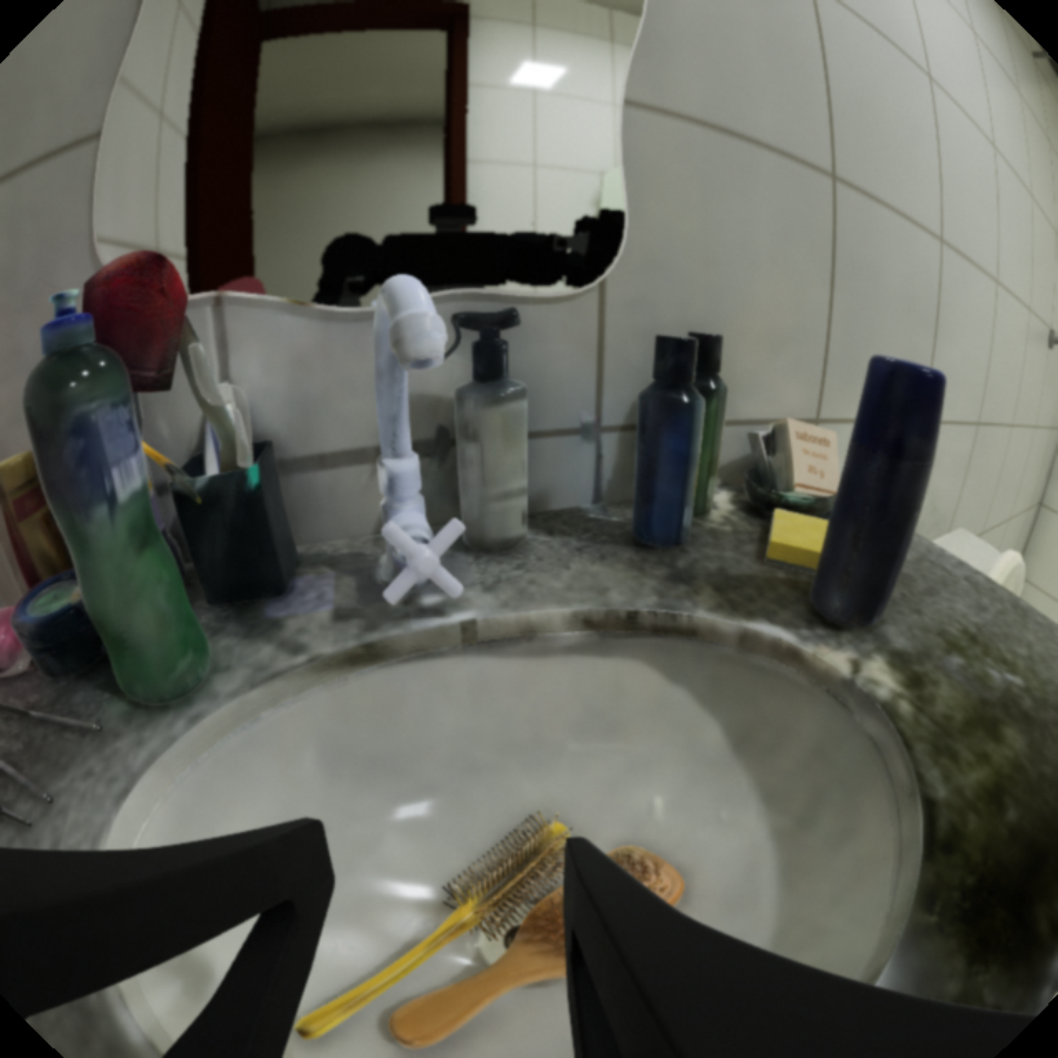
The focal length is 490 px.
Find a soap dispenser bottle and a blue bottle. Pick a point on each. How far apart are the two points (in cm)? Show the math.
Soap dispenser bottle: at (500, 484), depth ≈ 32.7 cm
Blue bottle: at (679, 413), depth ≈ 30.9 cm
Offset across the image ≈ 12.9 cm
Depth offset = 32.7 − 30.9 = 1.8 cm
Straight-line distance = √(offset across the image² + depth offset²) = √(12.9² + 1.8²) = 13.0 cm
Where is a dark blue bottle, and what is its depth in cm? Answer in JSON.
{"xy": [847, 551], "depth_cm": 24.6}
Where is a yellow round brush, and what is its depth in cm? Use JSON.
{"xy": [323, 1018], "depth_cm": 12.2}
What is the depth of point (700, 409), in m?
0.314
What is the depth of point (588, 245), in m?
0.328
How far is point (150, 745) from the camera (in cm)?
17.3
